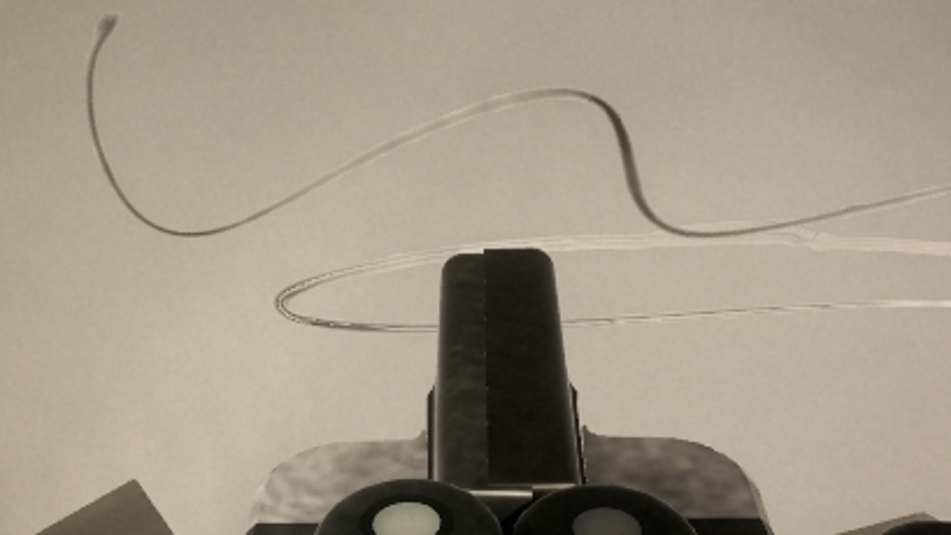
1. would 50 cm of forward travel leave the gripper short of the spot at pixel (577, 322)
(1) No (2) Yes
(1)
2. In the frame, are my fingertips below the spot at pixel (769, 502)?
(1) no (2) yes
(1)
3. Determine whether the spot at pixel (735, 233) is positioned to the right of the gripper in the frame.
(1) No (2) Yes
(2)
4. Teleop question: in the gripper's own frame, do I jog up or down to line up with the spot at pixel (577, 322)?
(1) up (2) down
(2)
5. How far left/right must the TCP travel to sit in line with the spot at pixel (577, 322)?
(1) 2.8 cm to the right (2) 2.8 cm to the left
(1)
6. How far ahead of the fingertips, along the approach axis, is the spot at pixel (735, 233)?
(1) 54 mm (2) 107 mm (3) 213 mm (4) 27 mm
(3)
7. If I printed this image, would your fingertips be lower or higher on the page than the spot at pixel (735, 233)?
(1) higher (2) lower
(2)
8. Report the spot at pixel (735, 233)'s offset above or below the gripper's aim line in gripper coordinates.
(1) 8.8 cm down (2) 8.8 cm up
(1)
